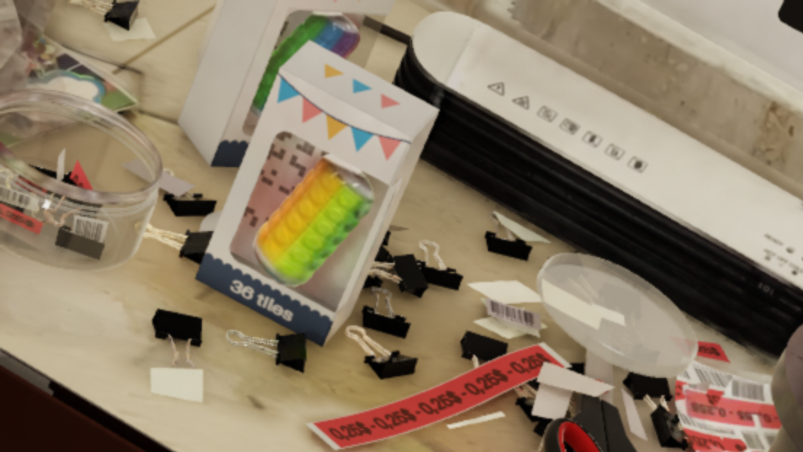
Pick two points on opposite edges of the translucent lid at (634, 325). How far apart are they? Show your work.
True span ≈ 10.2 cm
Edges: (541, 269), (692, 360)
Span in pixels = √((692 - 541)² + (360 - 269)²) = 176 px
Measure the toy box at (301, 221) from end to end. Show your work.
True span ≈ 14.6 cm
Edges: (261, 314), (367, 71)
Span in pixels = √((367 - 261)² + (314 - 71)²) = 265 px
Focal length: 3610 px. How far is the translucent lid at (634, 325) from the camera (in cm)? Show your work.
Distance from the camera = focal length × true span / span in pixels = 3610 × 10.2 / 176 = 209.2 cm
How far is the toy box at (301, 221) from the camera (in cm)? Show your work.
Distance from the camera = focal length × true span / span in pixels = 3610 × 14.6 / 265 = 198.9 cm
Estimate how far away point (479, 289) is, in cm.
207.6
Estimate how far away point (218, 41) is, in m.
2.059
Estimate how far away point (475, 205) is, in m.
2.158
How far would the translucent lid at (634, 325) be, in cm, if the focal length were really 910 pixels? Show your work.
Distance from the camera = focal length × true span / span in pixels = 910 × 10.2 / 176 = 52.7 cm
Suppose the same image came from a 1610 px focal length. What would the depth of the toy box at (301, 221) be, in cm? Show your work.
Distance from the camera = focal length × true span / span in pixels = 1610 × 14.6 / 265 = 88.7 cm
